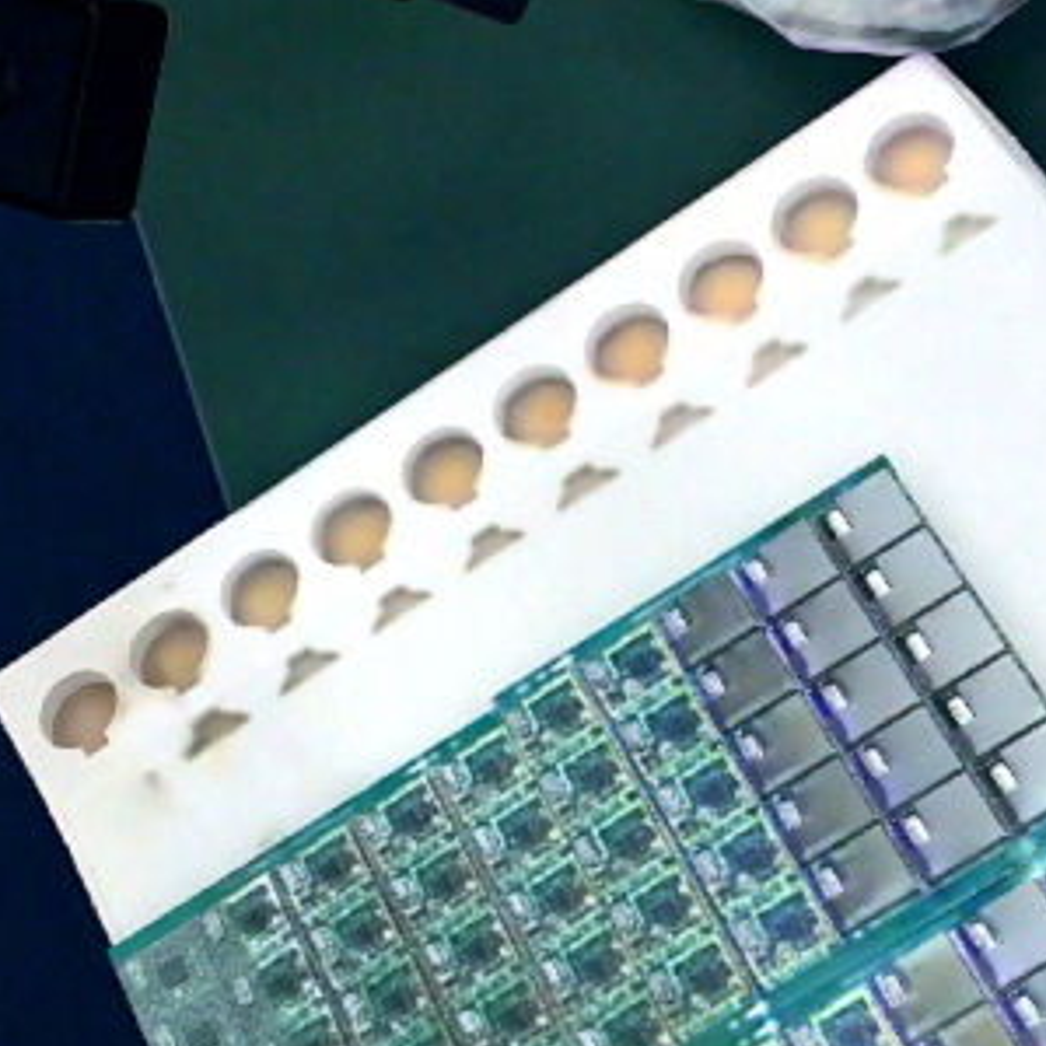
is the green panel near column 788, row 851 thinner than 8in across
yes
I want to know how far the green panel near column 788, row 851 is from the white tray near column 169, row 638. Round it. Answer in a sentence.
The actual distance between the green panel near column 788, row 851 and the white tray near column 169, row 638 is close to 7in.
